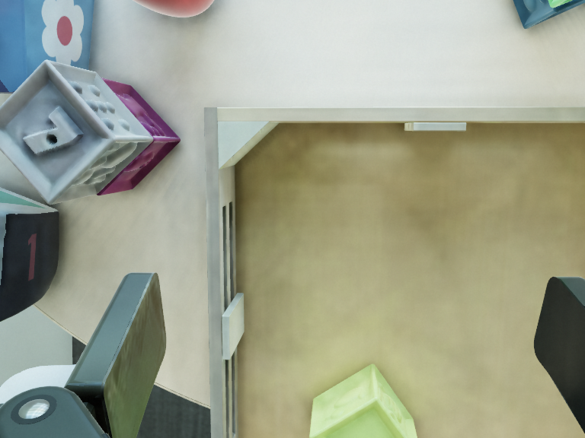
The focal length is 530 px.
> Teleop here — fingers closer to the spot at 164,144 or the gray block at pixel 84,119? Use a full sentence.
Relative to the fingertips, the closer of the spot at 164,144 and the gray block at pixel 84,119 is the gray block at pixel 84,119.
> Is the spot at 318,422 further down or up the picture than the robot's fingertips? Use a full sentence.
In the picture, the spot at 318,422 appears further down.
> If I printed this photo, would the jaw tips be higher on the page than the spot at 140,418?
Yes.
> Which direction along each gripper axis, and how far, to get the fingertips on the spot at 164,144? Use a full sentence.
Measured from the fingertips in the gripper frame, the spot at 164,144 lies 10.4 cm to the left, 4.4 cm down and 24.9 cm forward.
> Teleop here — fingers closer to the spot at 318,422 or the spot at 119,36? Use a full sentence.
Relative to the fingertips, the closer of the spot at 318,422 and the spot at 119,36 is the spot at 318,422.
